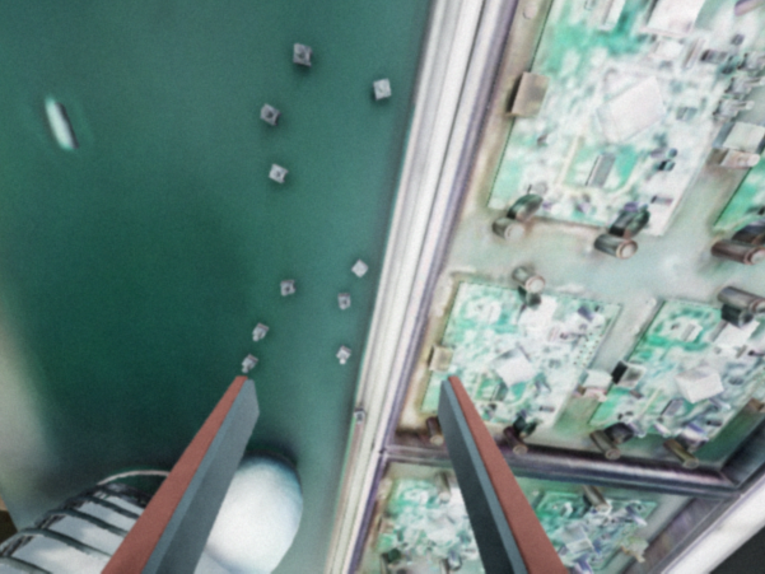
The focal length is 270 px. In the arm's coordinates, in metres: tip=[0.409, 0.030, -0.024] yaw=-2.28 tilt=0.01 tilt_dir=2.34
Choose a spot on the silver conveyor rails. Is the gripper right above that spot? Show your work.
Silver conveyor rails: pixel (461, 49)
Spot straight below the gripper: (351, 332)
Offset right in the image: about 0.046 m
Offset up in the image: about 0.135 m
Image right, in the arm's axes = (cos(yaw), sin(yaw)) = (cos(-2.28), sin(-2.28)) = (-0.651, -0.759)
Image up, in the arm's axes = (-sin(yaw), cos(yaw)) = (0.759, -0.651)
Move = offset right * image right + offset up * image up = 0.046 * (-0.651, -0.759) + 0.135 * (0.759, -0.651) = (0.073, -0.123) m
Target = tip + move = (0.409, 0.030) + (0.073, -0.123) = (0.482, -0.093) m
Distance to move = sqrt(0.073^2 + (-0.123)^2) = 0.143 m
Lined up (within 0.02 m)? 0.143 >= 0.02, so no
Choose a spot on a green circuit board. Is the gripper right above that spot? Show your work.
Green circuit board: pixel (645, 391)
Spot straight below the gripper: (351, 332)
Offset right in the image: about 0.195 m
Offset up in the image: about -0.049 m
Image right, in the arm's axes = (cos(yaw), sin(yaw)) = (cos(-2.28), sin(-2.28)) = (-0.651, -0.759)
Image up, in the arm's axes = (-sin(yaw), cos(yaw)) = (0.759, -0.651)
Move = offset right * image right + offset up * image up = 0.195 * (-0.651, -0.759) + (-0.049) * (0.759, -0.651) = (-0.164, -0.116) m
Target = tip + move = (0.409, 0.030) + (-0.164, -0.116) = (0.245, -0.086) m
Distance to move = sqrt((-0.164)^2 + (-0.116)^2) = 0.201 m
Lined up (within 0.02 m)? 0.201 >= 0.02, so no
